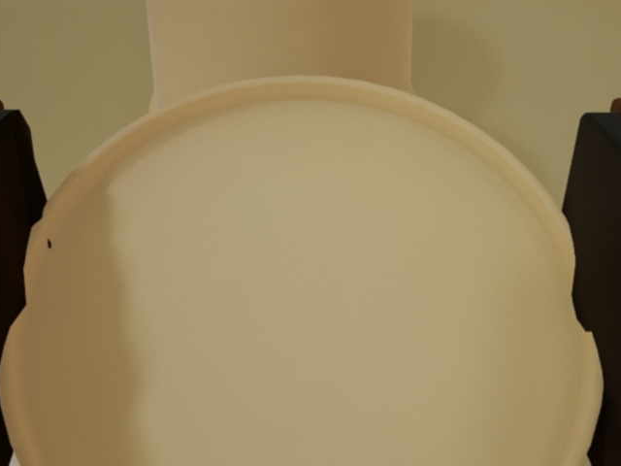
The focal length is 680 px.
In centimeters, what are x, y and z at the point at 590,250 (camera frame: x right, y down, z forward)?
(2.3, 0.1, 5.7)

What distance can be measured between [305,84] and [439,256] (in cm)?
2.3

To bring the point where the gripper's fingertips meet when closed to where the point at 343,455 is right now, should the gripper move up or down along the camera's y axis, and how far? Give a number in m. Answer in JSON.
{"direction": "down", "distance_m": 0.018}

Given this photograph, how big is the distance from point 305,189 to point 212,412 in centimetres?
2.4

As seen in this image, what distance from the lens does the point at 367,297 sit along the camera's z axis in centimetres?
6.2

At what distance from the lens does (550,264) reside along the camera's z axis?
6.3 cm

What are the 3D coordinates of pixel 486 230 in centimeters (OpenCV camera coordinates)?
(1.7, 0.0, 6.5)

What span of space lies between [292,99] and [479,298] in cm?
2.9

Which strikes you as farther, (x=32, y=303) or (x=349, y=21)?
(x=349, y=21)

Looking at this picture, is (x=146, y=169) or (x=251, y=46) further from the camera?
(x=251, y=46)

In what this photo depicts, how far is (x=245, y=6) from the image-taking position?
4.74 inches

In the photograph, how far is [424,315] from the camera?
61 millimetres

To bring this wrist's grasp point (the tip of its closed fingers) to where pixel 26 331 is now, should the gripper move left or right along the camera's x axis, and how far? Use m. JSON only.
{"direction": "left", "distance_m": 0.025}

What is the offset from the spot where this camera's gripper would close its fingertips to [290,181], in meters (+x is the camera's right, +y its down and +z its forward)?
(-0.001, -0.005, 0.003)

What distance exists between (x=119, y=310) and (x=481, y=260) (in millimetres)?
34

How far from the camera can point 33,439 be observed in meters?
0.054

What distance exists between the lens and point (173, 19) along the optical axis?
0.131 m

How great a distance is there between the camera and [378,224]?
0.215ft

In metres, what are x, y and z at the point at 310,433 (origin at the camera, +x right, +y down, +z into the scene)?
(0.000, 0.016, 0.055)

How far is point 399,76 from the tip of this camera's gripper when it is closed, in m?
0.095

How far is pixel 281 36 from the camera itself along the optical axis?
125 mm

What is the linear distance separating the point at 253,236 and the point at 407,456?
24 millimetres

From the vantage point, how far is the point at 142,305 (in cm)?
6.1

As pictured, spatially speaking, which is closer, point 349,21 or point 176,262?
point 176,262

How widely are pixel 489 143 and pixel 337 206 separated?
16 millimetres
